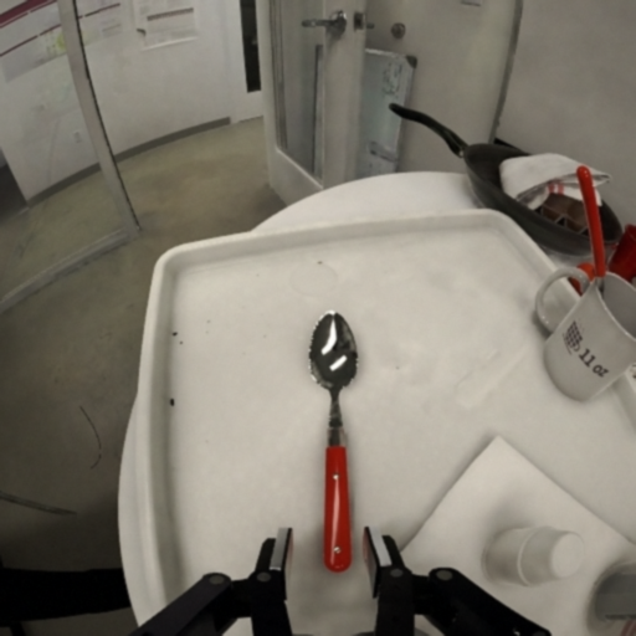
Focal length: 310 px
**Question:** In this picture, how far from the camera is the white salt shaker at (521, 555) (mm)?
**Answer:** 112 mm

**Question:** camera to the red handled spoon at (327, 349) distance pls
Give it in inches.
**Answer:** 9.9 in

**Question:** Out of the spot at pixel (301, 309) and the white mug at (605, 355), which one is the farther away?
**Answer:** the spot at pixel (301, 309)

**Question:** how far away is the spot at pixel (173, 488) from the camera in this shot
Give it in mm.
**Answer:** 183 mm

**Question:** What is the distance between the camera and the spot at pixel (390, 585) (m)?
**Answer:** 0.085 m

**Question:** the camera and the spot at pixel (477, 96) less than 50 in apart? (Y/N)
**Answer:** Y

